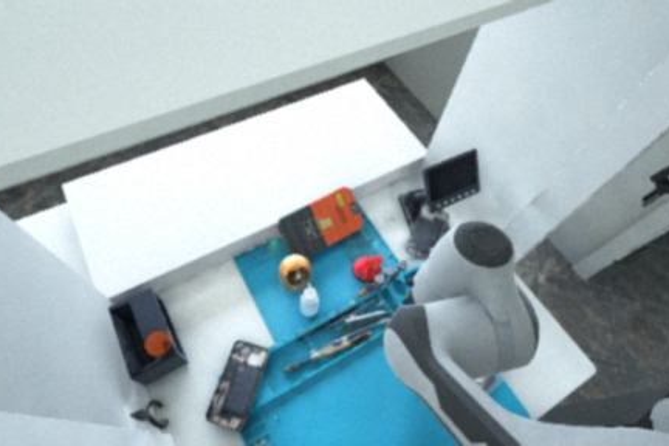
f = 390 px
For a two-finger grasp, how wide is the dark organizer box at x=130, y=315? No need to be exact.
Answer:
11 centimetres
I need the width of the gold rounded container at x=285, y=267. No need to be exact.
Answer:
6 centimetres
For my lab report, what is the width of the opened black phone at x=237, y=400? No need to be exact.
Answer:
7 centimetres
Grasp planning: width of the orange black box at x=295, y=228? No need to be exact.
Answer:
11 centimetres
